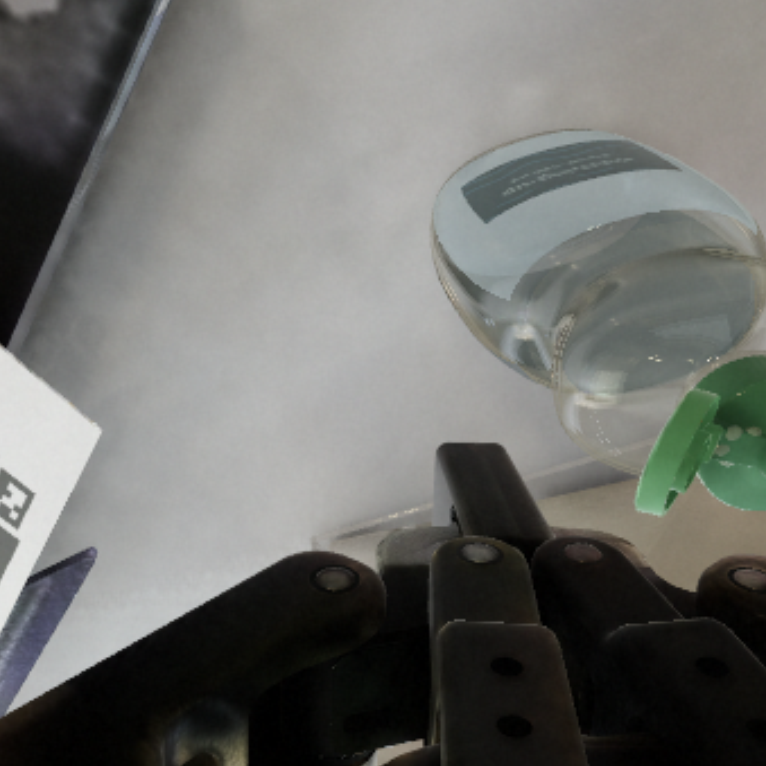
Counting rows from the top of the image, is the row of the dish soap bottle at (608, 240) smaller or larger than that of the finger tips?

smaller

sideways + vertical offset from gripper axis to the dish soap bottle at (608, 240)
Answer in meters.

0.054 m to the right; 0.020 m up

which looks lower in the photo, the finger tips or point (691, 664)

point (691, 664)

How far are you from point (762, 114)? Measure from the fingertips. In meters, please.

0.290 m

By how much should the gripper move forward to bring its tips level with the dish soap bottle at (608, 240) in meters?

0.107 m

